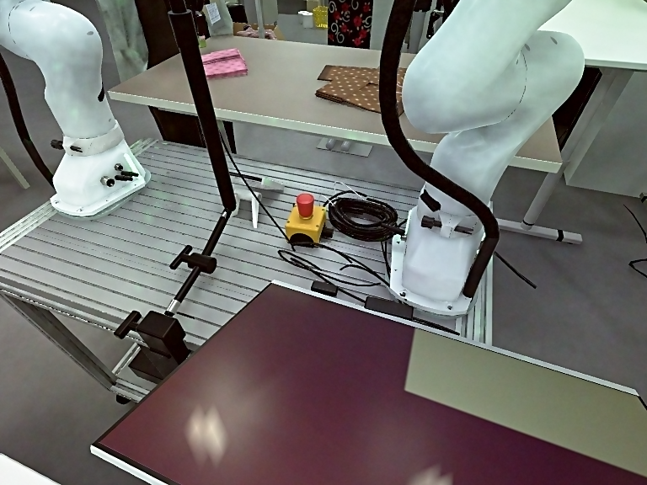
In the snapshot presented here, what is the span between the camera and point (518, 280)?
1.63 m

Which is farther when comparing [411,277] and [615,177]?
[615,177]

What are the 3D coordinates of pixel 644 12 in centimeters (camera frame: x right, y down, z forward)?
(147.8, -106.0, 159.6)

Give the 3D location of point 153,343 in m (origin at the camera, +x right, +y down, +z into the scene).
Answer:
(-0.275, 0.163, 0.561)

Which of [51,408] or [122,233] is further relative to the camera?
[51,408]

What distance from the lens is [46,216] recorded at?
32.33 inches

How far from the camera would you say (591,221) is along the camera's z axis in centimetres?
190.9

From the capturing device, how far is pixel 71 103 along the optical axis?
2.344 ft

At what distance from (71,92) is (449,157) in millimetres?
735

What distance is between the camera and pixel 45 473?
110.6cm

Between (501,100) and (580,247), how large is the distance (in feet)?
5.72

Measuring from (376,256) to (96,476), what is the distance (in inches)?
45.58

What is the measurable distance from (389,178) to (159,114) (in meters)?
1.34

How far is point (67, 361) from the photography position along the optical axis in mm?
1370

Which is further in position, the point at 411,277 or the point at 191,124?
the point at 191,124

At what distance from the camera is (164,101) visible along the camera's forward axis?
969mm

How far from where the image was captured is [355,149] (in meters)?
2.45
